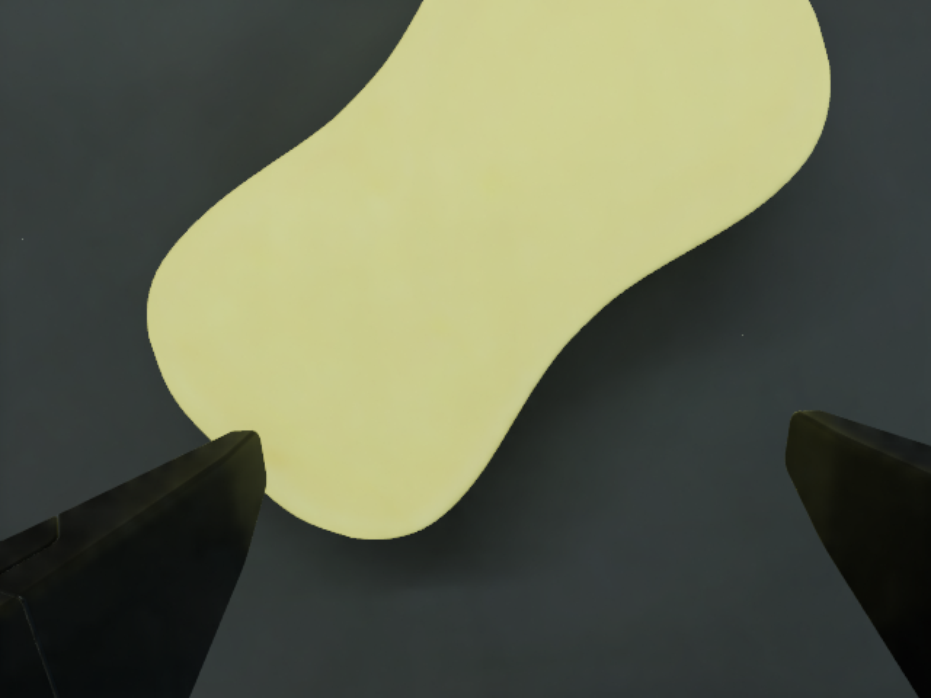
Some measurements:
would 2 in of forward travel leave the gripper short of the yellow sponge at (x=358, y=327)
Yes.
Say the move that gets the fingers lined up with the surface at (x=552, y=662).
1.0 in right, 6.6 in down.
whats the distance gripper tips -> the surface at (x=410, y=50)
5.6 in.
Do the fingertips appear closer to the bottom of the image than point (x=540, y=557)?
No.
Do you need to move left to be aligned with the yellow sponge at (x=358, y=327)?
Yes.
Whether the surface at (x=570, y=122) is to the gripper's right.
Yes.
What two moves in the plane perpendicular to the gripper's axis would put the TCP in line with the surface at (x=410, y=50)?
1.1 in left, 2.7 in up.
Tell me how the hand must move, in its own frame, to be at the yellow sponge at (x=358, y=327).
1.7 in left, 0.5 in down, 3.9 in forward.
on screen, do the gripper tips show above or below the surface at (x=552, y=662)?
Above.
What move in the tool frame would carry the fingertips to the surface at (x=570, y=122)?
0.8 in right, 1.9 in up, 4.4 in forward.
